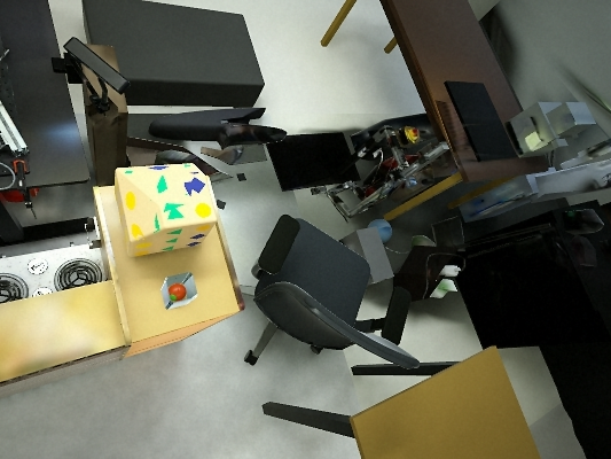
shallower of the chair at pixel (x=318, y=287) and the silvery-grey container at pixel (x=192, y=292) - the silvery-grey container
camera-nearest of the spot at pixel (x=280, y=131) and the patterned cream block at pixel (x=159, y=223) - the patterned cream block at pixel (x=159, y=223)
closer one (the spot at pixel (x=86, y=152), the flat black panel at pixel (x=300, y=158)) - the spot at pixel (x=86, y=152)
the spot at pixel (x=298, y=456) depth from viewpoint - 1.87 metres
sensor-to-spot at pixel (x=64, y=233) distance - 1.70 metres
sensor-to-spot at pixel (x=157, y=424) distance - 1.65 metres
